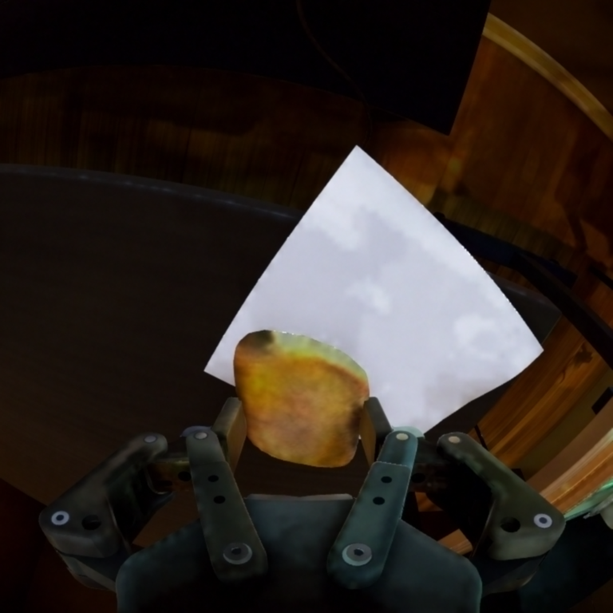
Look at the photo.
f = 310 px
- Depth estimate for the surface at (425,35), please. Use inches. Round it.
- 11 inches
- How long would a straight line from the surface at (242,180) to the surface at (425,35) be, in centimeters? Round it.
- 64 centimeters
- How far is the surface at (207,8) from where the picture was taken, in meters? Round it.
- 0.27 meters
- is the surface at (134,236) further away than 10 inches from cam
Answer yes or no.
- No
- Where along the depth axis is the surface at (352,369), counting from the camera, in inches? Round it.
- 5 inches
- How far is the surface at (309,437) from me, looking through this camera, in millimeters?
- 153 millimeters
